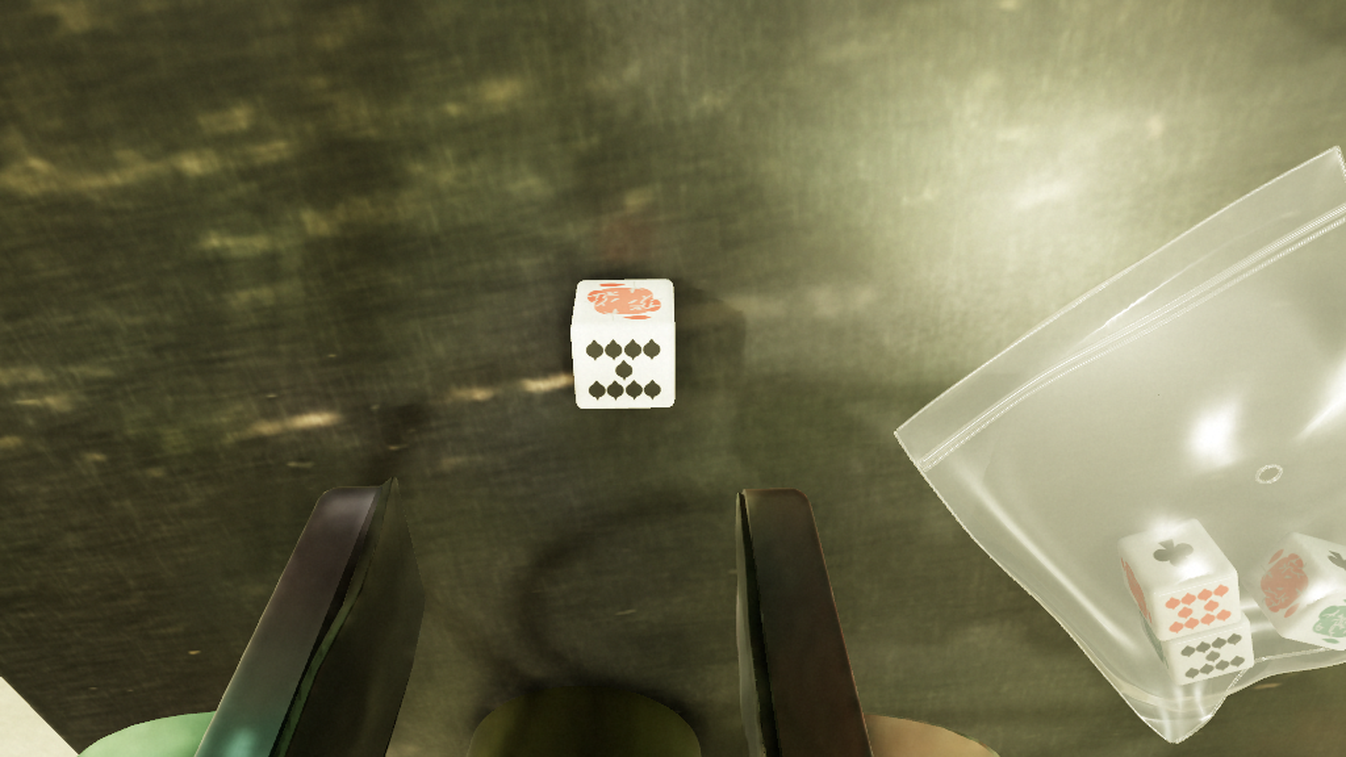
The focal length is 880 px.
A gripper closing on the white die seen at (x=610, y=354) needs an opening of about 16 mm.
